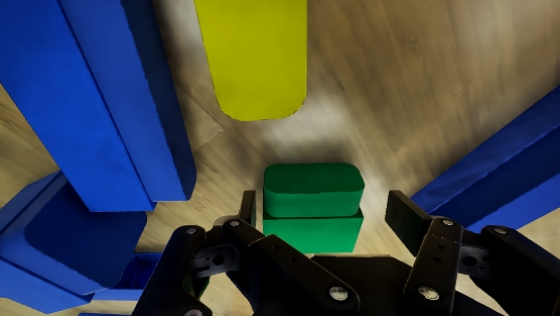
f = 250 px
Distance between the green block @ column 330, row 193 and the blue block @ column 91, row 251 please
I need it in millimeters. Return JSON. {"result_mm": 142}
Distance between the surface at column 28, row 107 and the surface at column 222, row 21 please
I need it in millimeters. Return JSON. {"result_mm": 102}
Distance between the surface at column 455, row 184 and the surface at column 12, row 287 please
I need it in millimeters. Return JSON. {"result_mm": 271}
Distance between the surface at column 366, row 88 and the surface at column 79, row 226 please
I need it in millimeters. Return JSON. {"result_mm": 179}
Estimate the distance from the camera to the green block @ column 330, row 193. I need it in millimeters. Return JSON. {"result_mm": 144}
